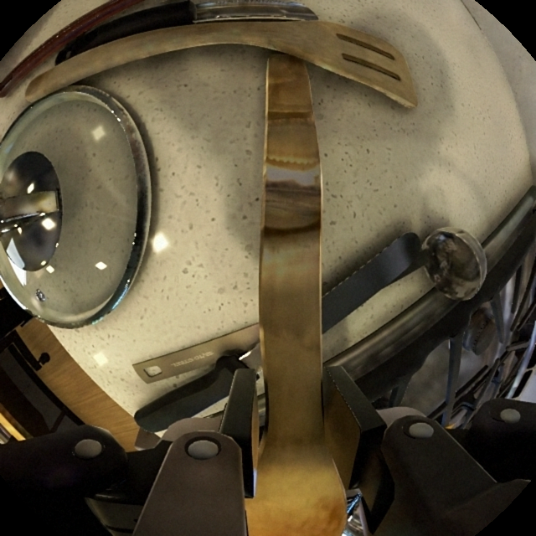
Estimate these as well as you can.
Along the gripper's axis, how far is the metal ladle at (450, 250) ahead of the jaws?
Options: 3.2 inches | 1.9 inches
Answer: 3.2 inches
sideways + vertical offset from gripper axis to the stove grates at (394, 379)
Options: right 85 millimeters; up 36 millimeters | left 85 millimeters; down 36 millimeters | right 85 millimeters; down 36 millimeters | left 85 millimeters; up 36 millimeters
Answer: right 85 millimeters; down 36 millimeters
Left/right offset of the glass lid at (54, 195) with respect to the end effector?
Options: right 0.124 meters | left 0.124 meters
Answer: left 0.124 meters
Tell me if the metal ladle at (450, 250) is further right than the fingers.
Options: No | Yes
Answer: Yes
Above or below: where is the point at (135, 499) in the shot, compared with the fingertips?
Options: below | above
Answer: below
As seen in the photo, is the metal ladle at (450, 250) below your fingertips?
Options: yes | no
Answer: no
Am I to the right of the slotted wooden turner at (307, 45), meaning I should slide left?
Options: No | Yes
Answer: No
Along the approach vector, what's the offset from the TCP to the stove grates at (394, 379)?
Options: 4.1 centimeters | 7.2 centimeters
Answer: 7.2 centimeters
